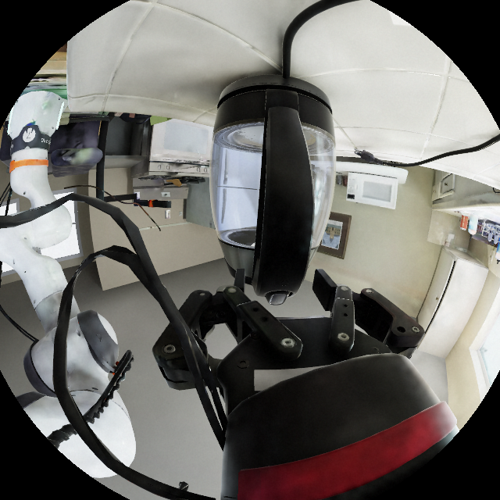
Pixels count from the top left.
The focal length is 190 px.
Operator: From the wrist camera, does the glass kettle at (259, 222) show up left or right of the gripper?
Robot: left
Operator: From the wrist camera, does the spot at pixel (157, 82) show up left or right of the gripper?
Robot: left
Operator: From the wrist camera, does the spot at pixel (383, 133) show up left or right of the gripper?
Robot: right
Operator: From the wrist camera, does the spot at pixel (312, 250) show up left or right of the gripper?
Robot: right
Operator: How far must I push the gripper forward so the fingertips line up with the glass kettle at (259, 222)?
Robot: 1.2 centimeters
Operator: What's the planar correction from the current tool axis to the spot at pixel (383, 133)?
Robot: right by 19.3 centimeters, up by 19.3 centimeters
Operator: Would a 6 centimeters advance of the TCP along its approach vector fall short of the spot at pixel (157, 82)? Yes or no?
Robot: no
